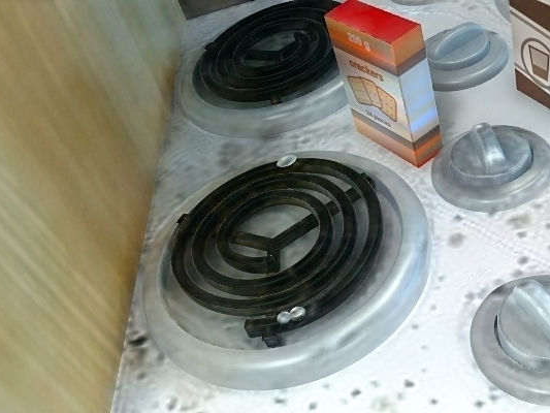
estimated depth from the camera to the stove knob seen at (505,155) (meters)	0.315
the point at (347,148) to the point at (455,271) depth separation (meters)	0.078
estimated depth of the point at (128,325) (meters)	0.327
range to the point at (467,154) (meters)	0.323
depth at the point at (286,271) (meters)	0.295
